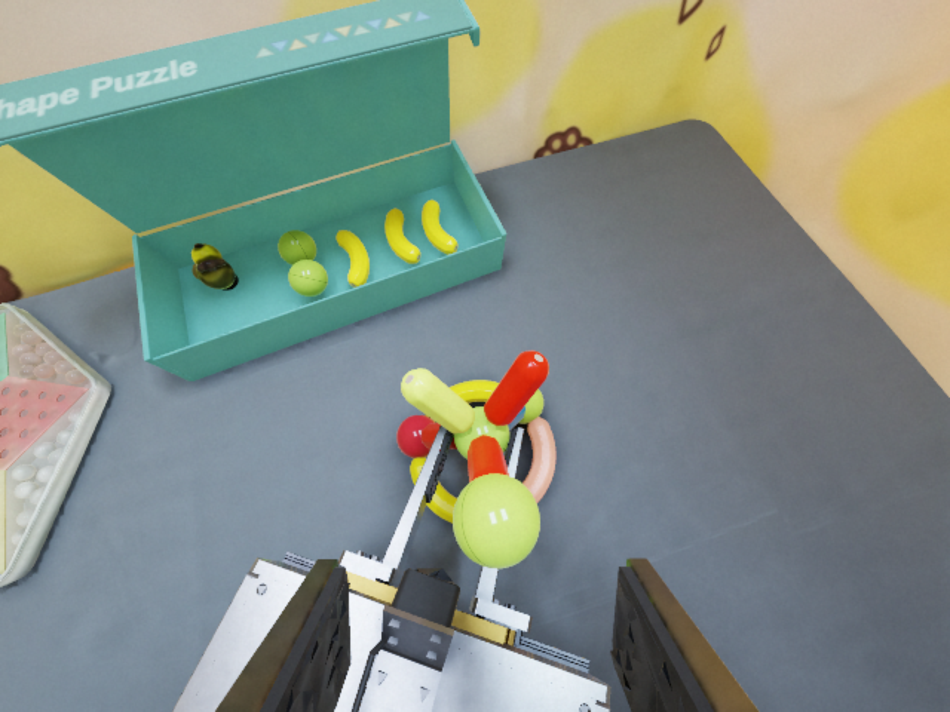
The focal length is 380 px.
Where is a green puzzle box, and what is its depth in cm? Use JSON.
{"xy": [215, 103], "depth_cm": 26.2}
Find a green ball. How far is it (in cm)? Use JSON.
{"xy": [496, 522], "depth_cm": 13.4}
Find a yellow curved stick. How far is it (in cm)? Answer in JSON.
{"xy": [392, 221], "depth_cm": 38.1}
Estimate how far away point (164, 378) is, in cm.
34.4
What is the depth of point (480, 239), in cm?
39.3
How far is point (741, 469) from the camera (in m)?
0.31
